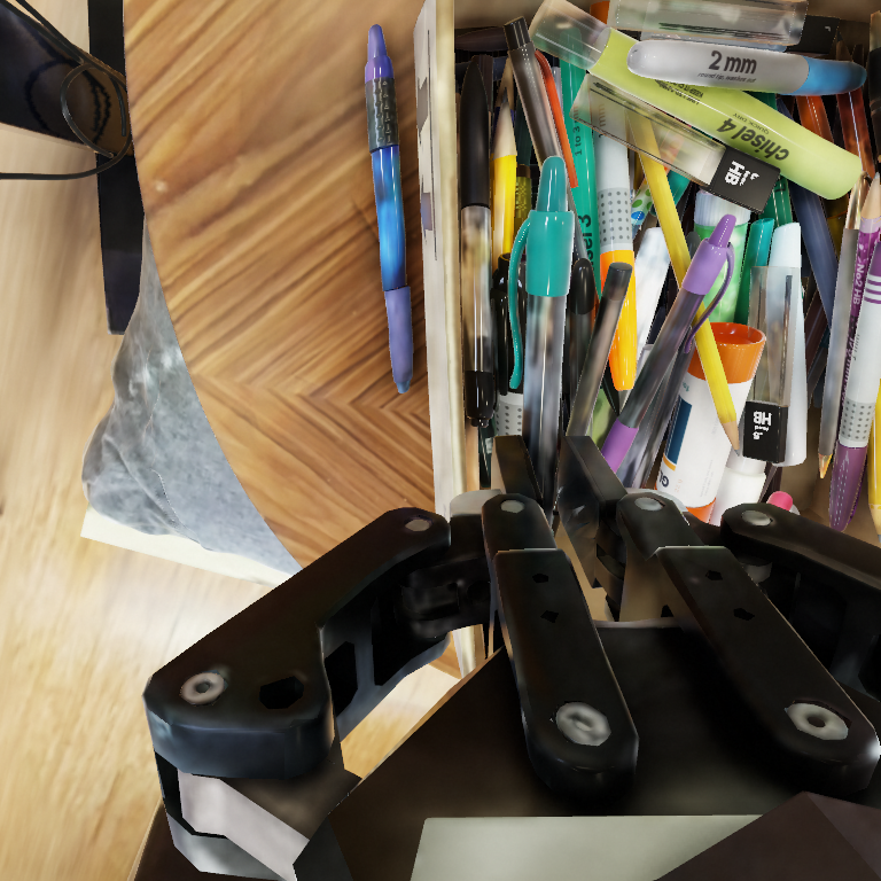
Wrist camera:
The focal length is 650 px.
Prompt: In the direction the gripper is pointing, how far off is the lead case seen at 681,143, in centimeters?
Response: 10 cm

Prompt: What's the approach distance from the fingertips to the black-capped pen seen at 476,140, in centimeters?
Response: 9 cm

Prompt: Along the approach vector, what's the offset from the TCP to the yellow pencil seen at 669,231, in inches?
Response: 4 in

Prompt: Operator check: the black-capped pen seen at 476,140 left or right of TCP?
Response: Left

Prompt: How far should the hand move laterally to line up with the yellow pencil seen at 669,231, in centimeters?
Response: Right by 6 cm

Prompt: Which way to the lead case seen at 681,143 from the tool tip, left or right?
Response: Right

